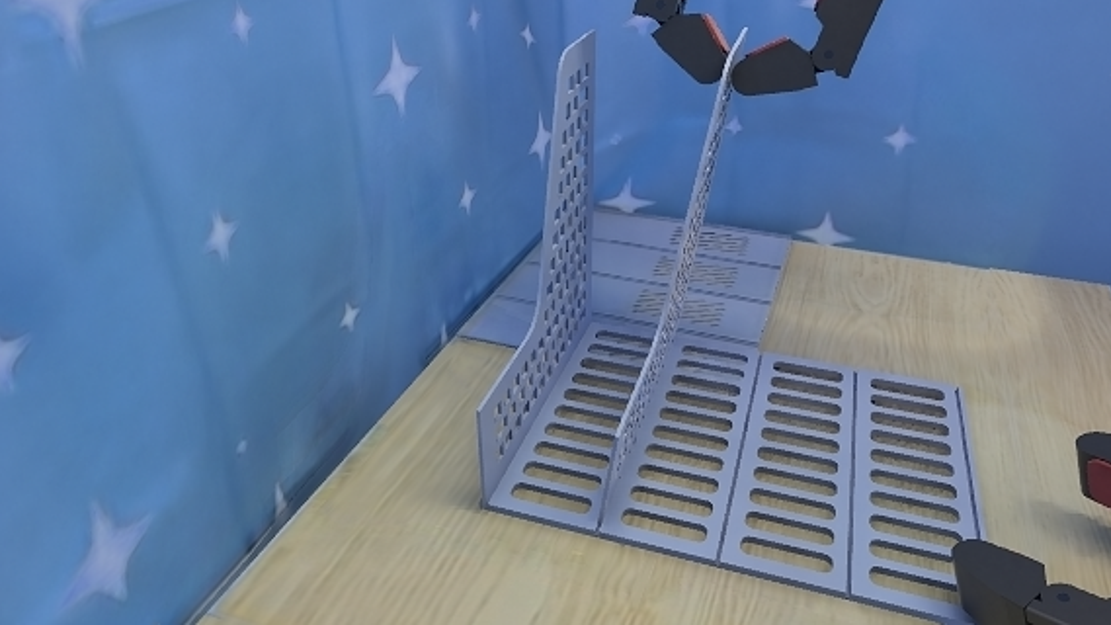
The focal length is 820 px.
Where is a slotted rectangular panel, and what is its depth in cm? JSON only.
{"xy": [846, 571], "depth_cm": 52.0}
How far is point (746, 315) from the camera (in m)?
0.803
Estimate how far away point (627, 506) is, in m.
0.569
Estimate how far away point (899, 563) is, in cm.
52.5
